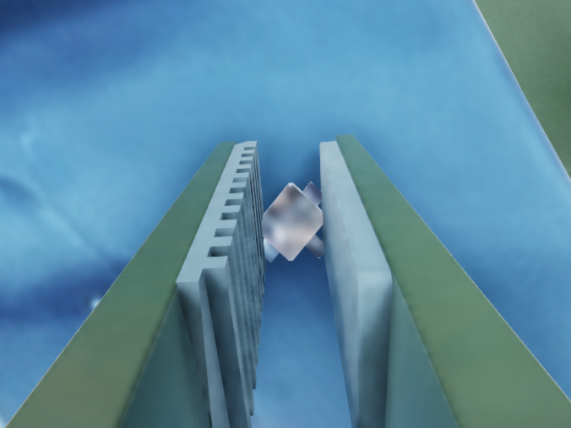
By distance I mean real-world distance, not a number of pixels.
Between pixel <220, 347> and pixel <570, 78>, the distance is 69 cm.
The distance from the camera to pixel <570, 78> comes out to 57 cm.
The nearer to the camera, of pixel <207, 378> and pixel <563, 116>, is pixel <207, 378>.
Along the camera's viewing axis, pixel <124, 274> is 4 cm out.
